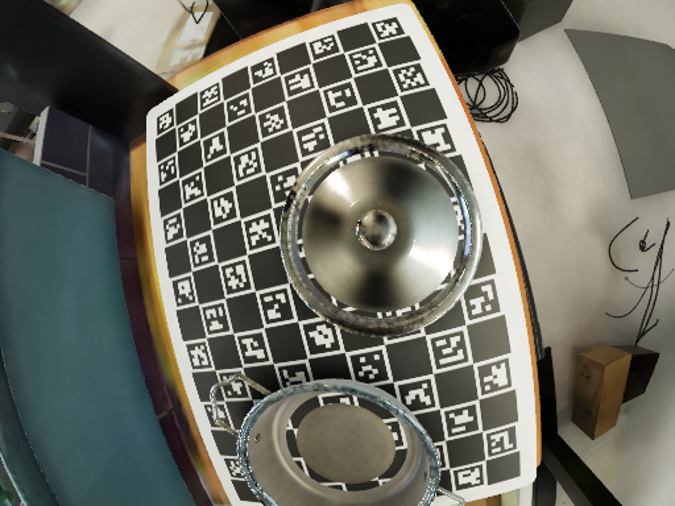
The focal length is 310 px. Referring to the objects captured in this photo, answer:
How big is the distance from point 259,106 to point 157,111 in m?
0.090

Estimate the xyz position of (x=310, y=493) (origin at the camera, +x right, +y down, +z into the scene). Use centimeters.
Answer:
(-1.6, 14.2, 14.5)

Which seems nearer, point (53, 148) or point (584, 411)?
point (53, 148)

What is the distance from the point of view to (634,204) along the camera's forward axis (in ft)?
2.024

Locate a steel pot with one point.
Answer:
[421,468]

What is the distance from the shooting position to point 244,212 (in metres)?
0.163

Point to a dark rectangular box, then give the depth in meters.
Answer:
[642, 359], 0.495 meters

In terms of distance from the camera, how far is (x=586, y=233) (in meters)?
0.652

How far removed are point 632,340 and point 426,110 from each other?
3.293 feet

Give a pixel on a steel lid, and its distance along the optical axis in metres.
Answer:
(398,224), 0.141 metres

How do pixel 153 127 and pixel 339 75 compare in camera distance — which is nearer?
pixel 339 75

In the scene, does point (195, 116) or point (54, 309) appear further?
point (195, 116)

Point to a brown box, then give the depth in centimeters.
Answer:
[599,405], 50.4 centimeters

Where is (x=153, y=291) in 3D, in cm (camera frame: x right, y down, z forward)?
(-14.9, 3.2, 22.1)

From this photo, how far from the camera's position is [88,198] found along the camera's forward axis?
0.152 meters

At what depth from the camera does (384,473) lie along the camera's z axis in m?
0.140

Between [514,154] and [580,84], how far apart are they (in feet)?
1.299

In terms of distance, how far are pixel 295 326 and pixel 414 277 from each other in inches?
2.51

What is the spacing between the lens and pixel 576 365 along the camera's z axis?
2.094ft

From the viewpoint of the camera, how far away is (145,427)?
14.9 cm

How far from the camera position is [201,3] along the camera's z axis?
3.066 feet
